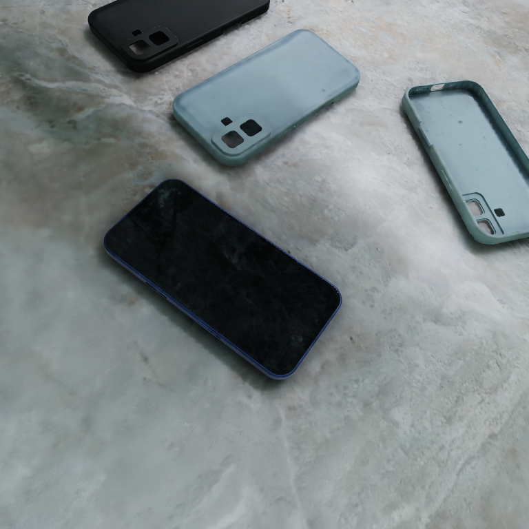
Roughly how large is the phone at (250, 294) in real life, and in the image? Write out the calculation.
True size: about 14.6 cm
Endpoints: (131, 209), (316, 341)
Size in pixels = sqrt((316 - 131)^2 + (341 - 209)^2) = 227 px
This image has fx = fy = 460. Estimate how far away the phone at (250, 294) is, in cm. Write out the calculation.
Distance from the camera = focal length * true size / size in pixels = 460 * 14.6 / 227 = 29.6 cm
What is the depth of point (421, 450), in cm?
26.4
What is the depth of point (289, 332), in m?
0.274
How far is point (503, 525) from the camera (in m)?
0.252
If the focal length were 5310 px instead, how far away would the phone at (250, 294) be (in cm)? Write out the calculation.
Distance from the camera = focal length * true size / size in pixels = 5310 * 14.6 / 227 = 341.5 cm
